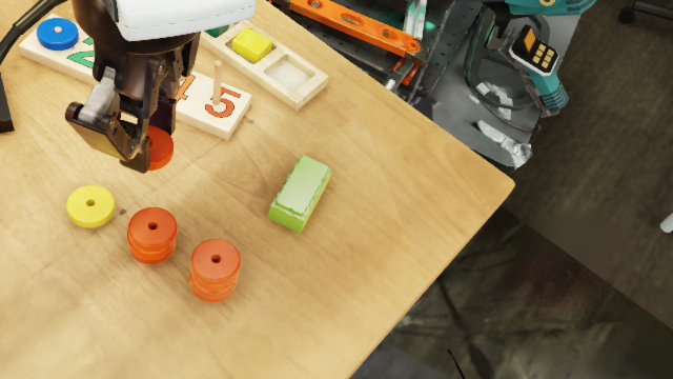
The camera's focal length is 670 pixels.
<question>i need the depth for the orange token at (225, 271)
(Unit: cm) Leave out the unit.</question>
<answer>50.0</answer>
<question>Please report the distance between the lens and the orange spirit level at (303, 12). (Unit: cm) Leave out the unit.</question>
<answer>90.8</answer>
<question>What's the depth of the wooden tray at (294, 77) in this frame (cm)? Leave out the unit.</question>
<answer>68.1</answer>
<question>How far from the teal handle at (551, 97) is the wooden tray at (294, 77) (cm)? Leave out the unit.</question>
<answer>40.0</answer>
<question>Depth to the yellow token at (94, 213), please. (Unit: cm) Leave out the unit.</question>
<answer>54.0</answer>
